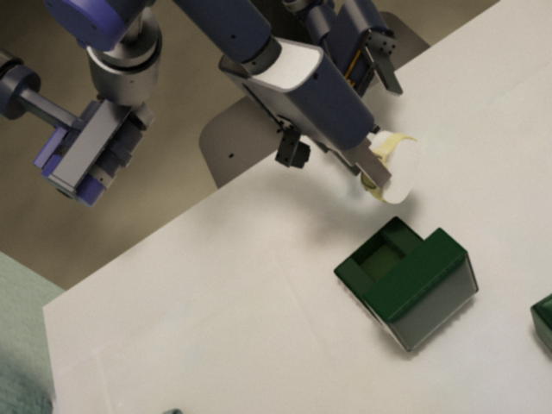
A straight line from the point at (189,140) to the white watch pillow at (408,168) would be 1.604 metres long.
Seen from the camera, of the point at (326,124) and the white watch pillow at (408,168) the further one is the white watch pillow at (408,168).
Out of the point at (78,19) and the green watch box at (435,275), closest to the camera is the point at (78,19).
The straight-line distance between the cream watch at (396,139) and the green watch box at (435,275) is 0.151 metres.
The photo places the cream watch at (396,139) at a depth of 0.646 metres.
